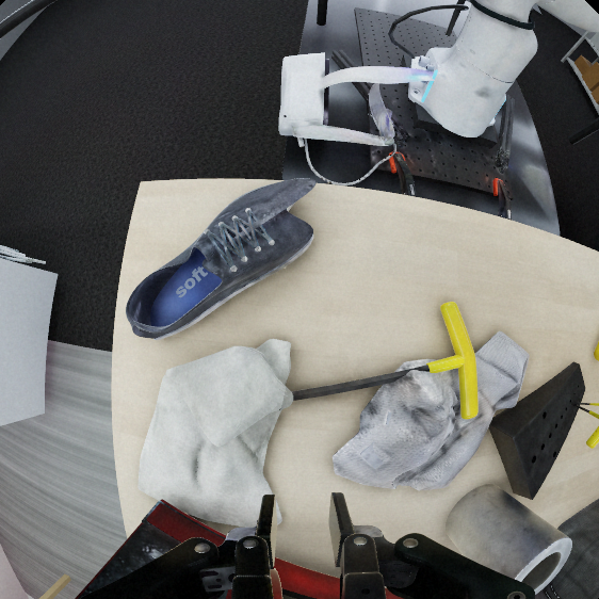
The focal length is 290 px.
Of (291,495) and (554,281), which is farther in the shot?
(554,281)

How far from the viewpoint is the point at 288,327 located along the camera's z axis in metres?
0.30

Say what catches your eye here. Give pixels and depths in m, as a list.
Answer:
- grey cloth (421, 444): 0.236 m
- large yellow hex key (468, 381): 0.267 m
- dark grey sneaker (263, 240): 0.259 m
- black wedge hex key stand (523, 426): 0.249 m
- white cloth (231, 434): 0.207 m

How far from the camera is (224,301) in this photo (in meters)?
0.29

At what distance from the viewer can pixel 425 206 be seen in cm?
32.0

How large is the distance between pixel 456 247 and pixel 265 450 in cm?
32.0

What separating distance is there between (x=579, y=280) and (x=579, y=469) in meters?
0.34

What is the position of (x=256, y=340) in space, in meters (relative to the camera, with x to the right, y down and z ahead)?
(-0.045, 0.043, 0.301)

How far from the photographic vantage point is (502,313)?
30.7cm

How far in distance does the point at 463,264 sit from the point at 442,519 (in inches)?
13.30

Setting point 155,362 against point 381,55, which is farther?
point 381,55

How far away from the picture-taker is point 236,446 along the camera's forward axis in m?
0.26

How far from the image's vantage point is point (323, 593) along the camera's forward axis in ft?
0.67

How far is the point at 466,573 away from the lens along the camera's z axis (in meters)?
0.05

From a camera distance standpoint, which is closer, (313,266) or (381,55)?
(313,266)

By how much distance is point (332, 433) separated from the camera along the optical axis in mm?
291

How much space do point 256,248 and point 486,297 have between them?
27.9 cm

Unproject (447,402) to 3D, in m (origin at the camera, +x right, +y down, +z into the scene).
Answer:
(0.150, 0.103, 0.255)
